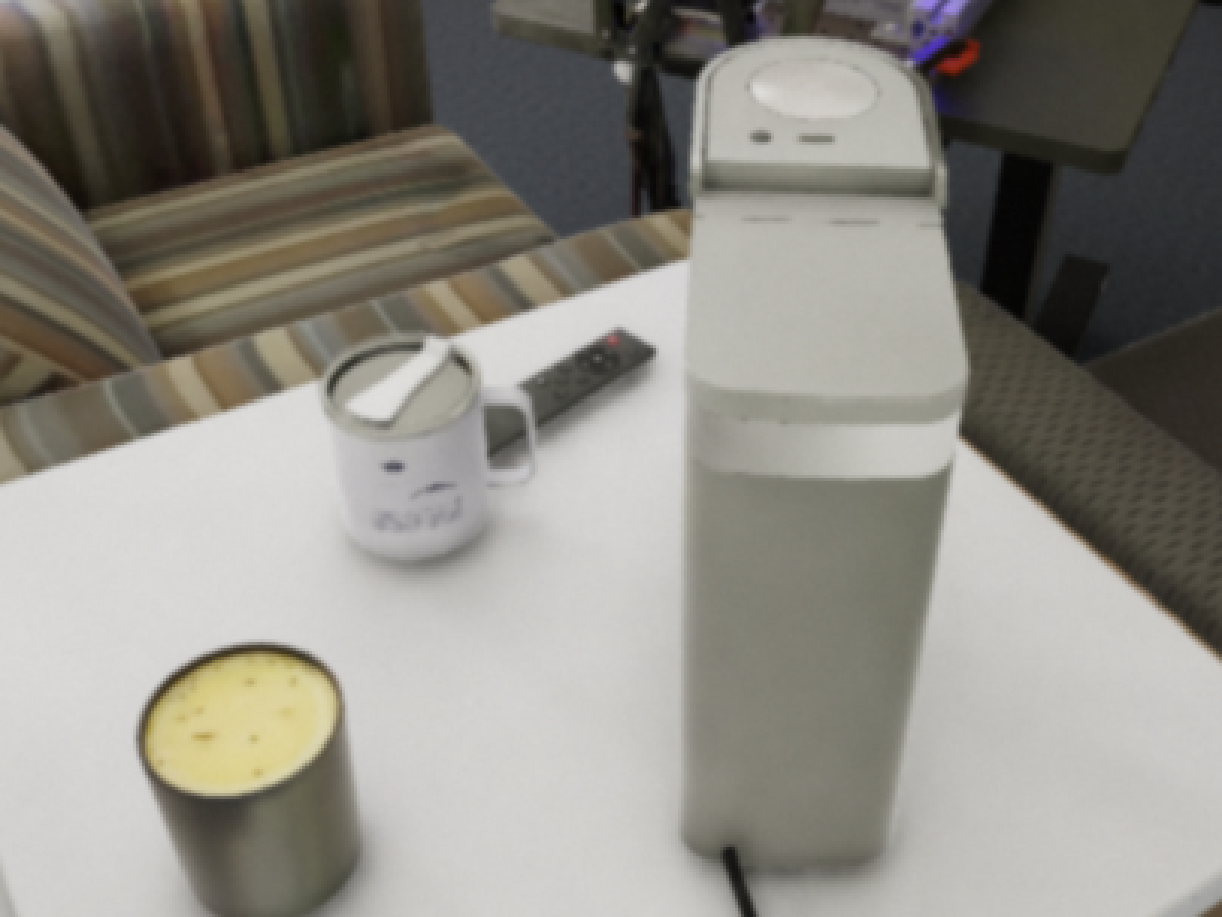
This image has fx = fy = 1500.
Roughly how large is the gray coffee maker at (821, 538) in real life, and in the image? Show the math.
Physical span ≈ 40.0 cm
Opposite edges: (814, 868), (832, 39)
Apparent span = sqrt((832 - 814)^2 + (868 - 39)^2) = 829 px
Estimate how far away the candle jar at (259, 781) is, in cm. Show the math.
Physical span ≈ 12.8 cm
Opposite edges: (216, 650), (303, 913)
Apparent span = sqrt((303 - 216)^2 + (913 - 650)^2) = 277 px
Depth = focal length * physical span / apparent span = 1500 * 12.8 / 277 = 69.3 cm
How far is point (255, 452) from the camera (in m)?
0.957
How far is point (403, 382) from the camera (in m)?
0.857
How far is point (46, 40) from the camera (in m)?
1.550
